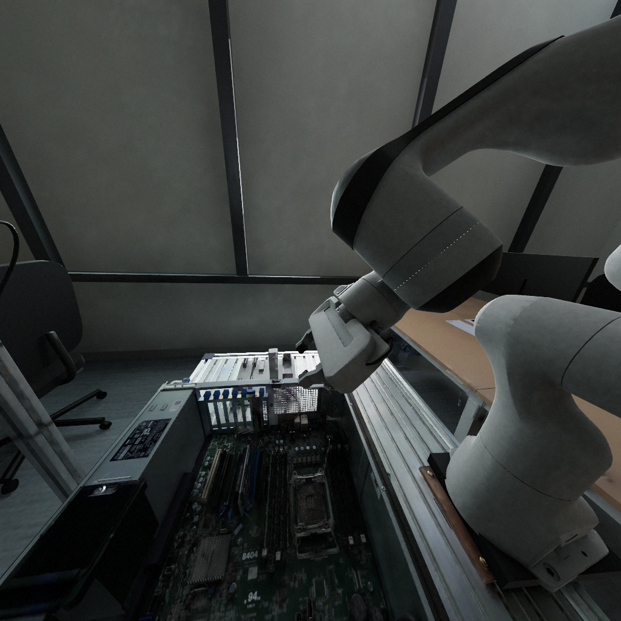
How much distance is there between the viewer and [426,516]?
0.351 meters

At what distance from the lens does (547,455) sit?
9.43 inches

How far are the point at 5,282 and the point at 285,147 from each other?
5.742 feet

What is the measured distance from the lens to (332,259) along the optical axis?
1.868 m

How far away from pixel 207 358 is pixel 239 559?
23.92 inches

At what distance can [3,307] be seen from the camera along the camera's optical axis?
81.6 cm

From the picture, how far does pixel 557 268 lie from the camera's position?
3.989 feet

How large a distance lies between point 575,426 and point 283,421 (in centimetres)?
50.1

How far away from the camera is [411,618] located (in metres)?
0.198

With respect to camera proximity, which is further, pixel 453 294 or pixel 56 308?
pixel 56 308

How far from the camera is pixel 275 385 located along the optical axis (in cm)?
42.9

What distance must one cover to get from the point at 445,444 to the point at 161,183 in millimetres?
2250

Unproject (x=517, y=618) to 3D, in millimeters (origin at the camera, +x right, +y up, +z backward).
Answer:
(292, -435, -259)

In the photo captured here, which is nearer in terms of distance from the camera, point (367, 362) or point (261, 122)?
point (367, 362)

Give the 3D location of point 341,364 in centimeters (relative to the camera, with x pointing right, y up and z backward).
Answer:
(3.5, -6.2, -20.9)

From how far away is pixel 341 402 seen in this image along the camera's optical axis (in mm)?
449

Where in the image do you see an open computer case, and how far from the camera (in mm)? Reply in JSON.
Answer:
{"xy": [202, 557], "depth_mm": 276}

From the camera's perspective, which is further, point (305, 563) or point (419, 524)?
point (419, 524)
